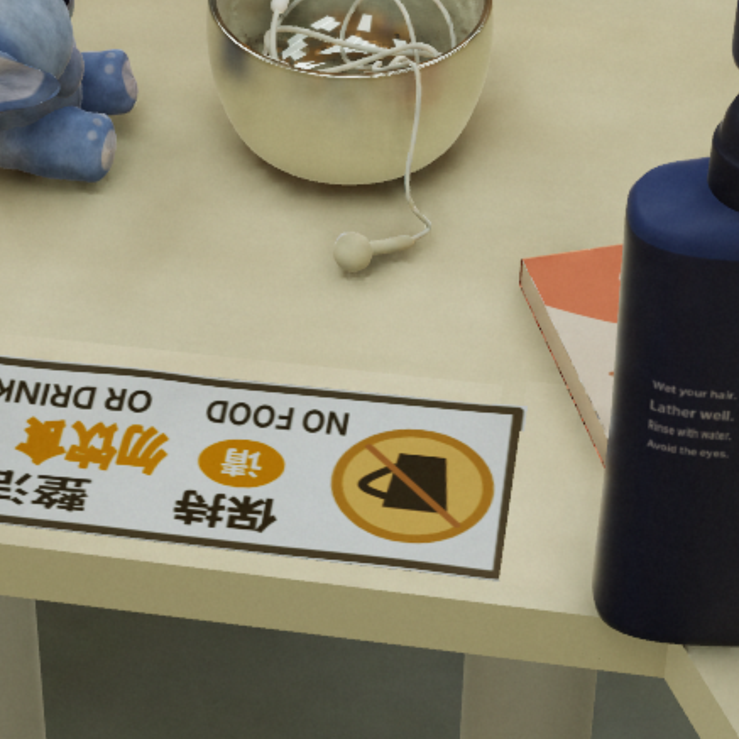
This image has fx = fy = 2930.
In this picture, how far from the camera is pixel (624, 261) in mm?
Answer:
The distance between the lens and pixel (624, 261) is 875 mm.
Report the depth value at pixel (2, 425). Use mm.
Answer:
In this image, the depth of pixel (2, 425) is roughly 1038 mm.
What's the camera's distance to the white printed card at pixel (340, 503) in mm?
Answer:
The camera depth at the white printed card at pixel (340, 503) is 1010 mm.
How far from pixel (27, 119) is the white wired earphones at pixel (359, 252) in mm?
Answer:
Between the white wired earphones at pixel (359, 252) and pixel (27, 119), the distance is 142 mm.
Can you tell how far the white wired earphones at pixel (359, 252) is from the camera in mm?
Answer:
The white wired earphones at pixel (359, 252) sit 1096 mm from the camera.
